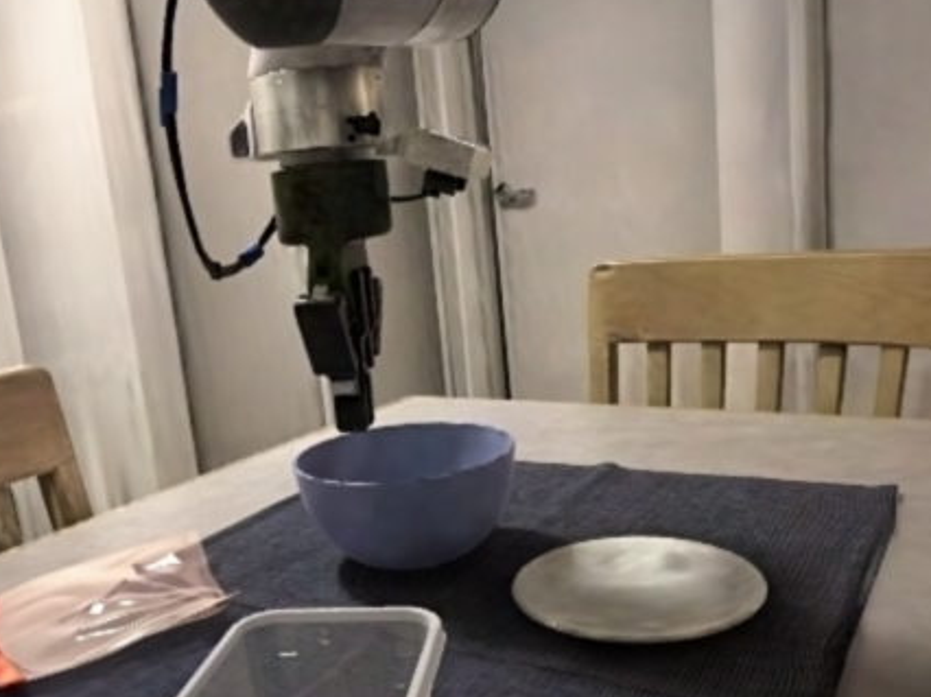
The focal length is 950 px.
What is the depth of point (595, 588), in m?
0.558
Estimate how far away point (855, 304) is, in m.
0.993
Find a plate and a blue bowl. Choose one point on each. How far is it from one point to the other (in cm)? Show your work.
Plate: pixel (680, 601), depth ≈ 52.9 cm
Blue bowl: pixel (401, 508), depth ≈ 57.4 cm
Gap in the image plane ≈ 16.2 cm
Depth gap = 57.4 − 52.9 = 4.5 cm
Straight-line distance = √(gap in the image plane² + depth gap²) = √(16.2² + 4.5²) = 16.8 cm
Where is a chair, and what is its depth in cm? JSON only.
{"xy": [663, 309], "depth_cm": 111.7}
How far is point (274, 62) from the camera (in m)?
0.566
